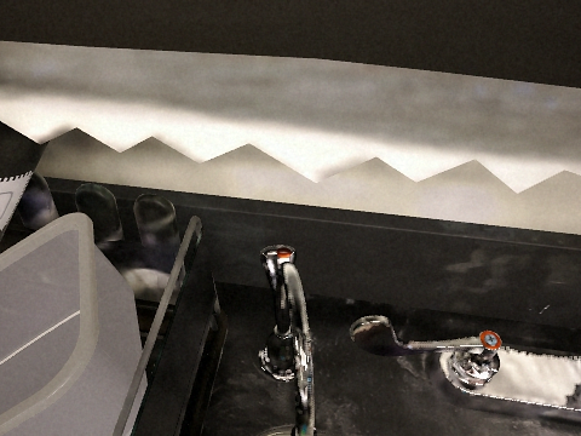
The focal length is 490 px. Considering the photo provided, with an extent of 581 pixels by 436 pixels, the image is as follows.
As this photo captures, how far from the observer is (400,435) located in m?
0.371

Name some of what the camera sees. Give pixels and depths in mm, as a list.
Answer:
- faucet handle [373,328]: 313 mm

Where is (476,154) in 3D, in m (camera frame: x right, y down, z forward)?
(0.046, -0.016, 0.126)

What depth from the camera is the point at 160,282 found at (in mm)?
341

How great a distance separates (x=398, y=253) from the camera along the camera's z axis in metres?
0.386

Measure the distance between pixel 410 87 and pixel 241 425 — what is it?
12.59 inches

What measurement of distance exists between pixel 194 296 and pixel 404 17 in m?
0.265

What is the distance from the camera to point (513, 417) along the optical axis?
1.258 feet

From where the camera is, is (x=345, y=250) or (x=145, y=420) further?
(x=345, y=250)

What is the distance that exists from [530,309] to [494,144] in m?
0.342

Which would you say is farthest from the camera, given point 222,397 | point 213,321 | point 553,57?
point 222,397

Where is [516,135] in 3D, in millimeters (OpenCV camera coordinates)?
(55, -20, 125)

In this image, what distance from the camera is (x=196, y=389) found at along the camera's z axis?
14.69 inches

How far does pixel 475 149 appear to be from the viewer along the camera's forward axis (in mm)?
126

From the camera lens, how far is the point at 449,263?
388 mm

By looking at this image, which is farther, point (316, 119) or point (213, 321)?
point (213, 321)

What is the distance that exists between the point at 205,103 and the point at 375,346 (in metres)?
0.252

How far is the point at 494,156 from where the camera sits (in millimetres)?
127
